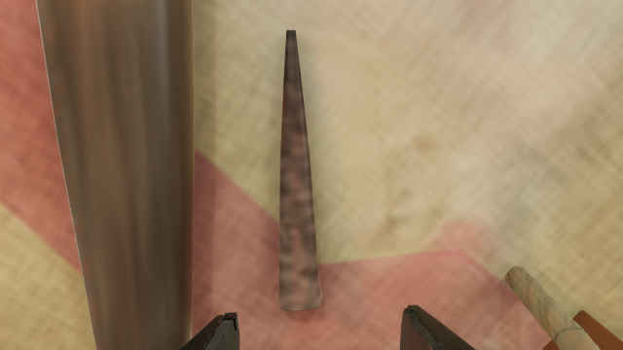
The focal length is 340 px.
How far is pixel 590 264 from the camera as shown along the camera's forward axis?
143mm

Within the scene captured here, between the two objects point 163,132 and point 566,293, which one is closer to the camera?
point 163,132

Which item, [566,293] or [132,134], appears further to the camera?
[566,293]

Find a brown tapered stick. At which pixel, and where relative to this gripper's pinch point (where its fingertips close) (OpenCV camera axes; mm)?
[299,242], offset (-6, -17, 32)

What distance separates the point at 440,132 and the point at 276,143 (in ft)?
0.20

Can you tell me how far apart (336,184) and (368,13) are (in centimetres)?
6.3

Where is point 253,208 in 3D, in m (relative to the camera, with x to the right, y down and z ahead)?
(-0.022, 0.013, 0.133)

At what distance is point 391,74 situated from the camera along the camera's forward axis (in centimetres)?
12.6

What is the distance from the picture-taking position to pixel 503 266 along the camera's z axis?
5.57 inches

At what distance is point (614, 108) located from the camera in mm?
132

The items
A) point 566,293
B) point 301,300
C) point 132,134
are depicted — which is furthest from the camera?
point 566,293

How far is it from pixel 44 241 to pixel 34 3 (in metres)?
0.09

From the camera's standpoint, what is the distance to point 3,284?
0.442 feet

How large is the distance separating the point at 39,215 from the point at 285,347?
0.11 m

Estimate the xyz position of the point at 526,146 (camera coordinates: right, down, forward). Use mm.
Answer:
(83, -11, 133)

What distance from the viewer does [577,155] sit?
13.4 cm

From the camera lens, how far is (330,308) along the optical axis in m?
0.14

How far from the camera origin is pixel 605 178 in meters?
0.14
